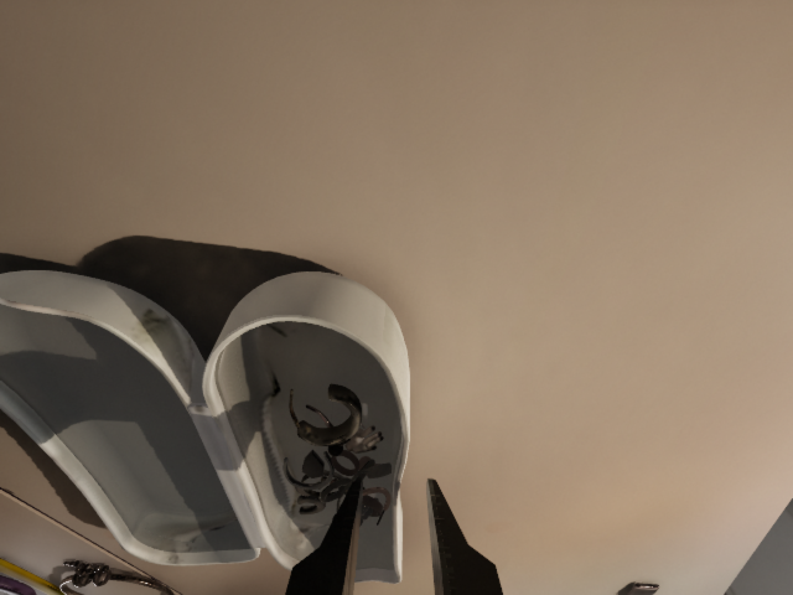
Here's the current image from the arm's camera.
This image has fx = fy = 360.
Relative to the gripper, the silver bangle near 87,574 is on the left.
The hoop earring near 342,430 lies ahead of the gripper tips, along the gripper axis, by 15 mm.
The sideways correction needed to align the end effector with the hoop earring near 342,430 is 19 mm to the left.
The lateral offset of point 278,506 from the gripper fingertips is 53 mm to the left.
Aiming the tool tip at point 336,431 without moving forward requires 21 mm to the left and 7 mm up.
